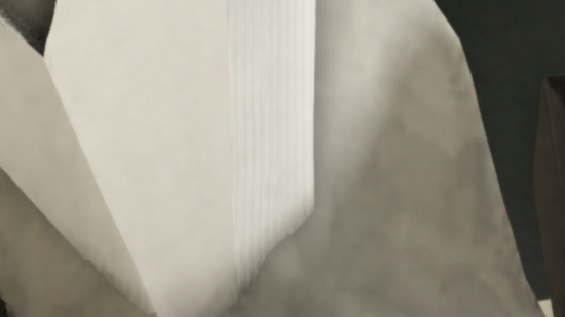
Checking point x=501, y=180 against point x=214, y=292, the one with less depth is point x=214, y=292.
The straight-line distance between point x=454, y=205 and point x=501, y=180 is 0.093 m.
The segment joining point x=323, y=232 and point x=427, y=299 has a length of 0.006 m.
The z-distance from the camera to point x=441, y=133 is 0.065 m.
Point x=427, y=299 is at a depth of 0.059 m.
